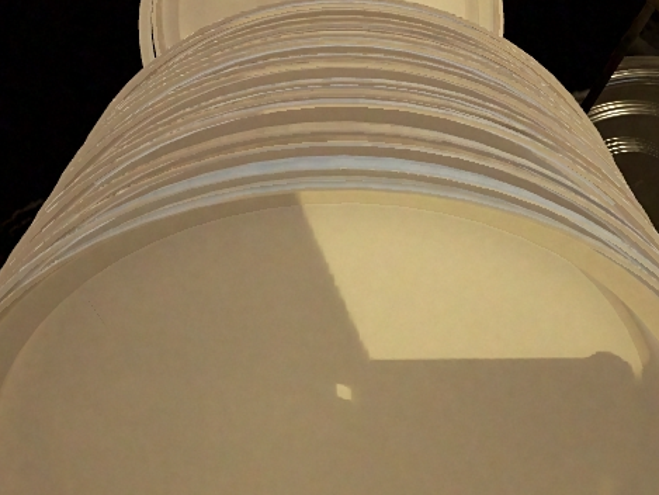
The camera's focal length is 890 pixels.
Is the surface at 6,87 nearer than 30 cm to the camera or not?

Yes

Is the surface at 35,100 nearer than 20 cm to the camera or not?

No

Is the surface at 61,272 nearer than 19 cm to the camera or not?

Yes

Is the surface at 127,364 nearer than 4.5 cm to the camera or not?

No

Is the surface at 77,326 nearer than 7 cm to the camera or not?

No

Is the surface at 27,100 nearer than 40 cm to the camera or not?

Yes

